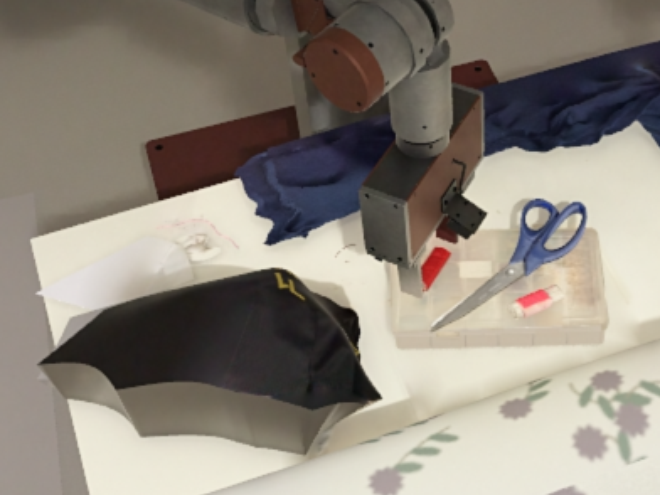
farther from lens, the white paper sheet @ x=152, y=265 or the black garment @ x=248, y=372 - the white paper sheet
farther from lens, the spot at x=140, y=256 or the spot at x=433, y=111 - the spot at x=140, y=256
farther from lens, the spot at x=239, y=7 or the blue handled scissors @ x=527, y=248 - the blue handled scissors @ x=527, y=248
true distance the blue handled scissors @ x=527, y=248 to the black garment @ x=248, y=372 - 30.8 cm
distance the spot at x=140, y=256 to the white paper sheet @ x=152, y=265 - 1.7 cm
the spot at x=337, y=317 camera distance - 119.9 cm
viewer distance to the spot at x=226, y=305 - 114.4 cm
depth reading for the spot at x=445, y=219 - 121.6 cm
